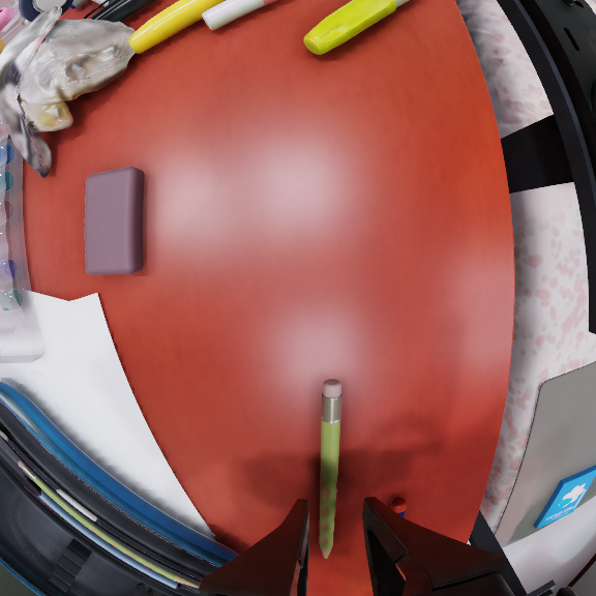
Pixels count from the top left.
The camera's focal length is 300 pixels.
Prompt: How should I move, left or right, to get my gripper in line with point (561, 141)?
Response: Right

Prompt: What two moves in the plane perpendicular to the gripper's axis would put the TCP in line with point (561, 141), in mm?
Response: Right by 135 mm; up by 188 mm

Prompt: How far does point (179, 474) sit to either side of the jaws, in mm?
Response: Left by 77 mm

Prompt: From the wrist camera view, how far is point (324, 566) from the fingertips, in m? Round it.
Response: About 0.08 m

